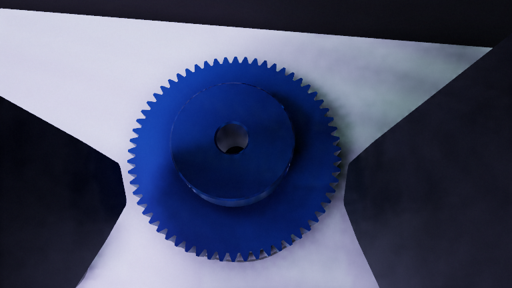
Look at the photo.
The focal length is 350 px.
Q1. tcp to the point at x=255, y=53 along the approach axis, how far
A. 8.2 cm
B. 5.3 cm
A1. B

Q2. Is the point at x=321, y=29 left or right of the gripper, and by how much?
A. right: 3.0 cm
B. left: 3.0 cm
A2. A

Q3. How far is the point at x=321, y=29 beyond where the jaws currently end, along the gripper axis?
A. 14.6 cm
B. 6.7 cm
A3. B

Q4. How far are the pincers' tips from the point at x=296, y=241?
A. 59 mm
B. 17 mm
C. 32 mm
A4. C

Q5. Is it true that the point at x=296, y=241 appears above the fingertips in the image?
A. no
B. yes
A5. A

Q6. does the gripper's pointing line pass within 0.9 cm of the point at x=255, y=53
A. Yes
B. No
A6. B

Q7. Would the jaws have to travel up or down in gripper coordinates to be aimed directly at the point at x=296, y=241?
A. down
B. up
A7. A

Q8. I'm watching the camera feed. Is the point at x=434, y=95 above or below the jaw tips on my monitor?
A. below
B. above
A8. B

